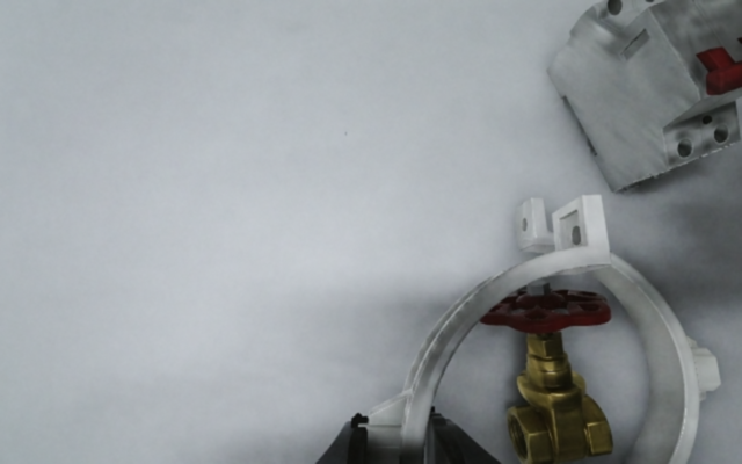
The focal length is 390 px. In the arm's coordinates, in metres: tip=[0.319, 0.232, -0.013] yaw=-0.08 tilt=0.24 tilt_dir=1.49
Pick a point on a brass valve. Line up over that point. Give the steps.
Brass valve: at (540, 437)
Going straight down, the gripper lands at: (383, 393)
Gap right in the image ≈ 0.060 m
Gap up in the image ≈ -0.012 m
Image right, in the arm's axes = (cos(yaw), sin(yaw)) = (cos(-0.08), sin(-0.08)) = (0.997, -0.080)
Image up, in the arm's axes = (-sin(yaw), cos(yaw)) = (0.080, 0.997)
Move = gap right × image right + gap up × image up = 0.060 × (0.997, -0.080) + (-0.012) × (0.080, 0.997) = (0.059, -0.017) m
New position = tip + move = (0.319, 0.232) + (0.059, -0.017) = (0.378, 0.215) m
Length of the move = √(0.059² + (-0.017)²) = 0.061 m
Lined up before the move (within 0.02 m)? 0.061 ≥ 0.02, so no
